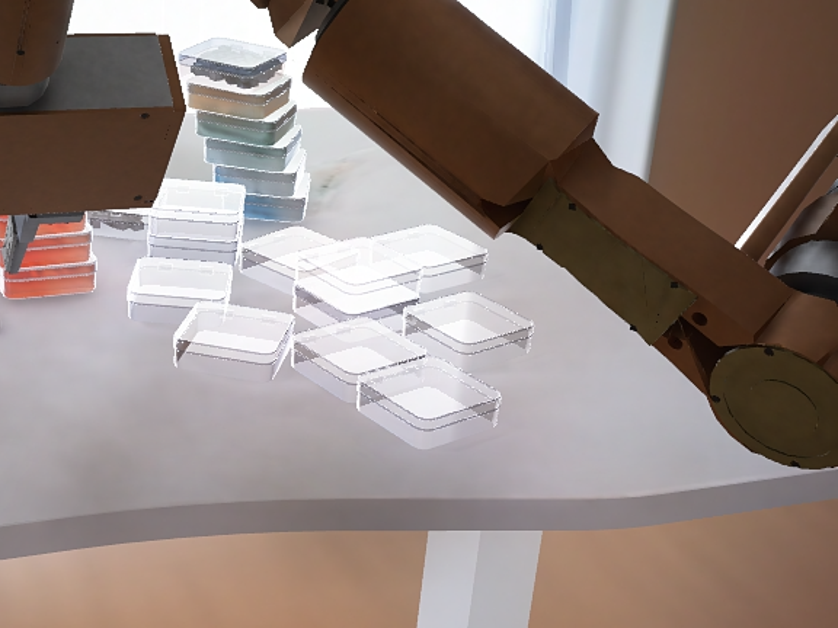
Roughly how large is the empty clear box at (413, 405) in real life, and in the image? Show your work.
Physical size ≈ 6.2 cm
Opposite edges: (370, 418), (487, 385)
Size in the image = √((487 - 370)² + (418 - 385)²) = 122 px
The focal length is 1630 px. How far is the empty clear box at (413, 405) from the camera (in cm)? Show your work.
Depth = focal length × physical size / size in the image = 1630 × 6.2 / 122 = 82.8 cm
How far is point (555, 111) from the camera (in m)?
0.57
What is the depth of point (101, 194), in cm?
77.6
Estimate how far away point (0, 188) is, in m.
0.75
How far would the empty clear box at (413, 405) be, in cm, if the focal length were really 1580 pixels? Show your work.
Depth = focal length × physical size / size in the image = 1580 × 6.2 / 122 = 80.3 cm
